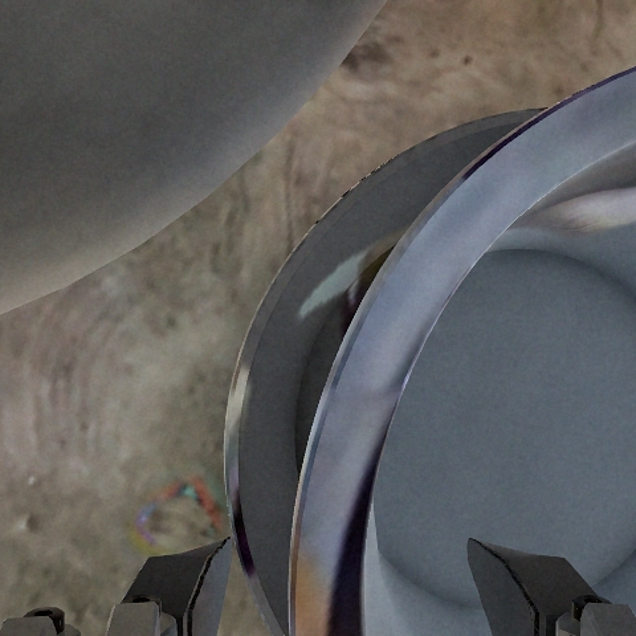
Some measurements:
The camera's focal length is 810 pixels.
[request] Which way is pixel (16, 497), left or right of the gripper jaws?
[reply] left
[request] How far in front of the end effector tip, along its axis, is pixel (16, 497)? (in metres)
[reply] 0.115 metres
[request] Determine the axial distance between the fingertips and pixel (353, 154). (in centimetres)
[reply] 14.0 centimetres
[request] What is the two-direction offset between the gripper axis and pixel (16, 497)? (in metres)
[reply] left 0.118 metres; down 0.020 metres
